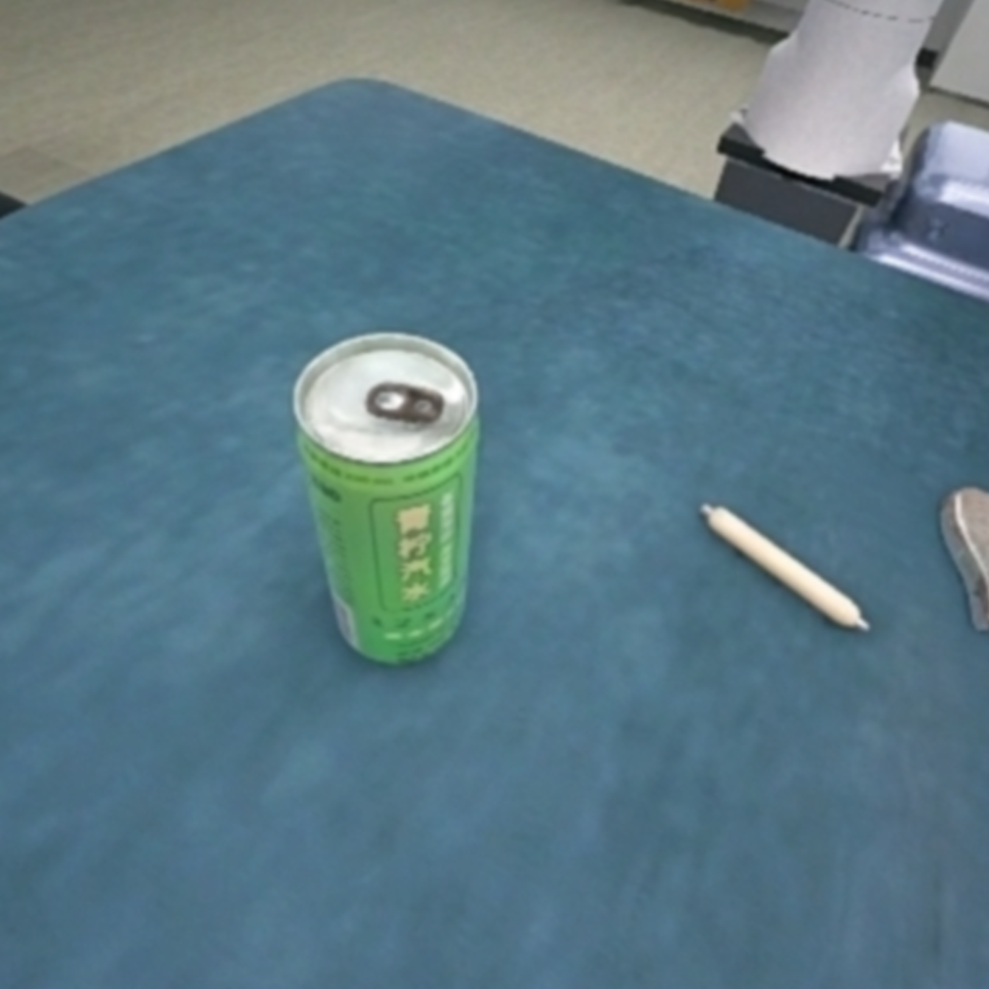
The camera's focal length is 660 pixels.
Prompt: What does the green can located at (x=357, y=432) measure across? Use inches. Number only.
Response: 2.1

